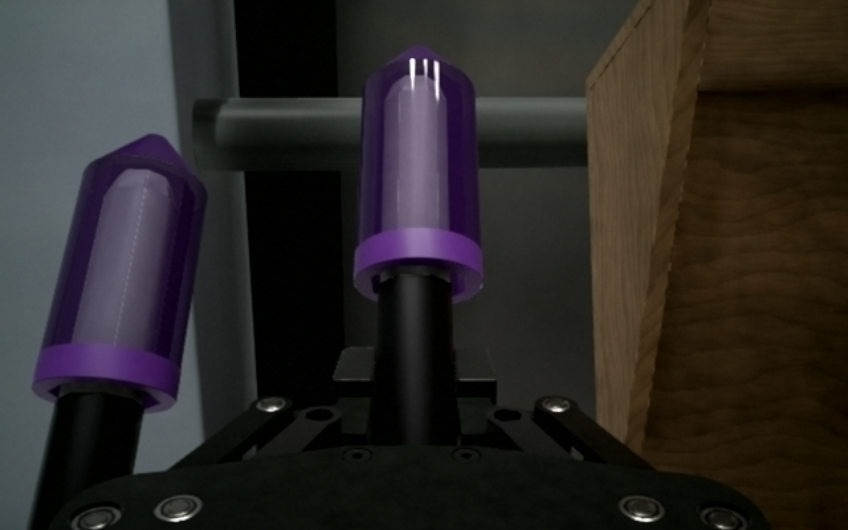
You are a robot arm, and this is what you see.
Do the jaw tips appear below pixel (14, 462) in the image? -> no
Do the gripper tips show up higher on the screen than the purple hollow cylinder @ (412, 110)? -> no
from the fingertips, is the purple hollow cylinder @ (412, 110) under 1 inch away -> no
